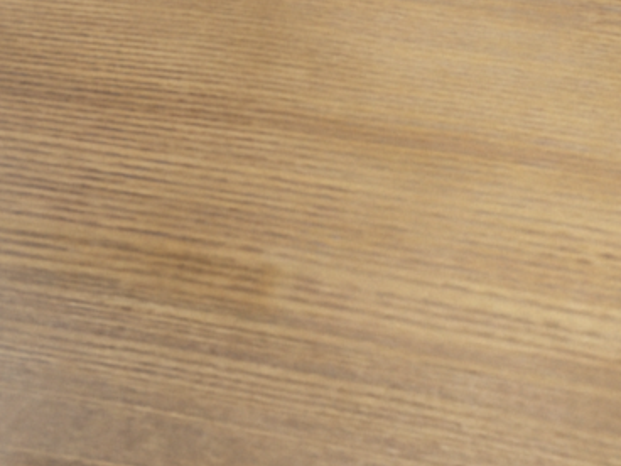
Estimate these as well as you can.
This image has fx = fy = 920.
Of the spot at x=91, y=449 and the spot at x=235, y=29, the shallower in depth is the spot at x=91, y=449.
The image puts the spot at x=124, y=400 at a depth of 231 millimetres.
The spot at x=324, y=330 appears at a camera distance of 234 millimetres.
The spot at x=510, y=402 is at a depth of 220 millimetres.
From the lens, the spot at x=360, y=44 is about 271 millimetres away.
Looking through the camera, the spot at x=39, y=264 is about 250 millimetres away.
